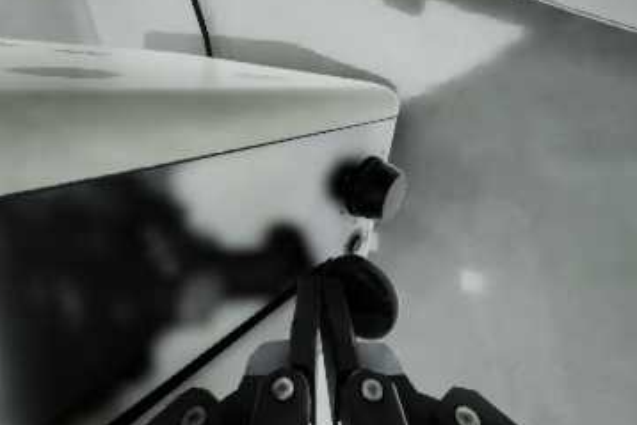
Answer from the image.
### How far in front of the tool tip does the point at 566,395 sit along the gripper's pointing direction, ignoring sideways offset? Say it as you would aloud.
one centimetre

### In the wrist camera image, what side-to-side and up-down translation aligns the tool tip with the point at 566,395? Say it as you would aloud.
thirteen centimetres right; seven centimetres down

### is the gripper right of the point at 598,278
no

